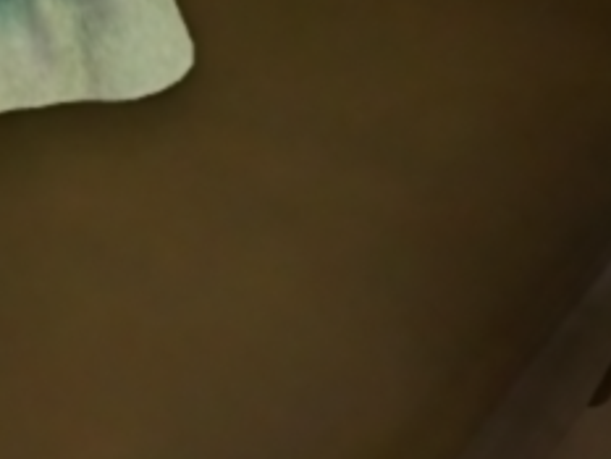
> How much distance separates the camera from point 436,428?
230 millimetres
> Estimate the true distance between point 368,287 and point 489,266.
37 millimetres
> How long would a straight line from point 1,85 to point 182,420 be?
103 millimetres
> Point 489,266 is how far from the camera?
258 millimetres
> Give me the range from the camera to point 182,420.
211 millimetres
> Okay, point 30,127 versus point 187,415: which one's closer to the camera?
point 187,415
> how far point 187,415 from point 30,127
117 millimetres
